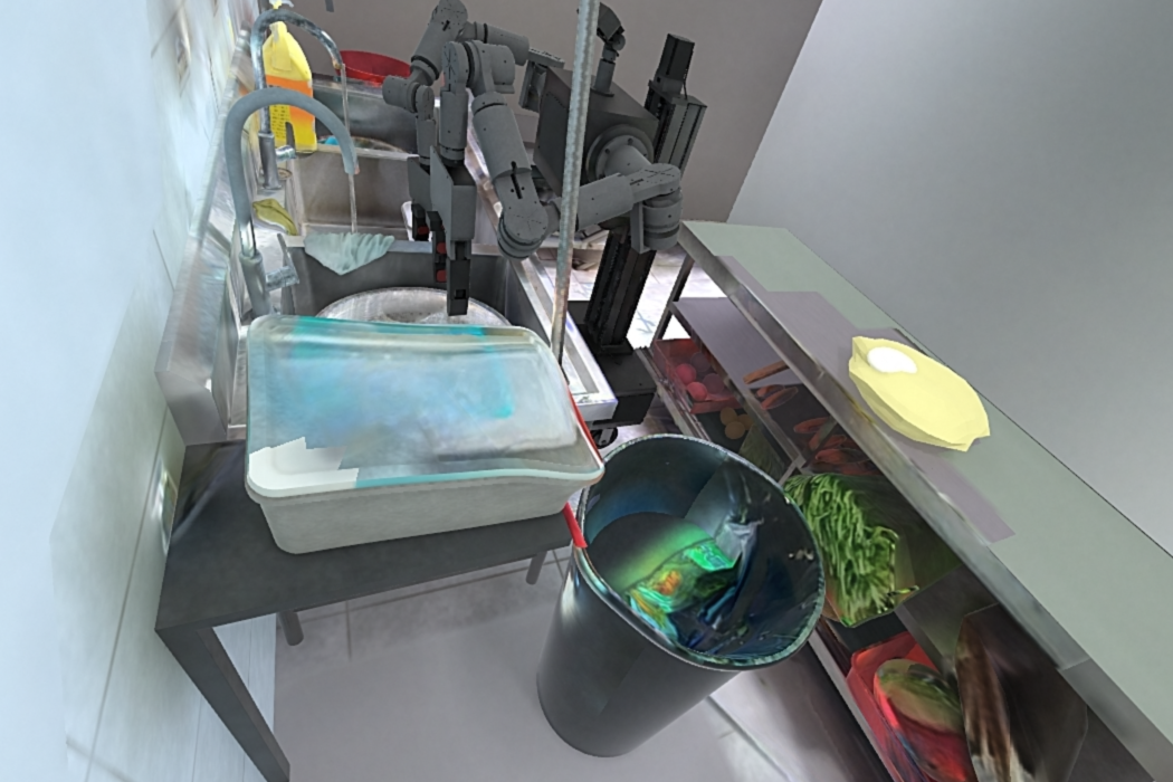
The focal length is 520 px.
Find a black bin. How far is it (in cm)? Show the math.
Location: (728, 581)
Edge pixels: (655, 735), (727, 450)
Apparent size = √((727 − 655)² + (735 − 450)²) = 294 px
Actual size ≈ 63.0 cm
Depth = focal length × actual size / apparent size = 520 × 63.0 / 294 = 111.4 cm
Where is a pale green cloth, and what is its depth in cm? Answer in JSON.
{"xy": [341, 258], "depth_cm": 121.8}
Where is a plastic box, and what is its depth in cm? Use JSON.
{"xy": [494, 494], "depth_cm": 70.9}
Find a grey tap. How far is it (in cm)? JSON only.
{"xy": [267, 97], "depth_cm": 76.3}
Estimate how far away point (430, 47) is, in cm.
127.4
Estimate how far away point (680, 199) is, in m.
1.059
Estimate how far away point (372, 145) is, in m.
2.047
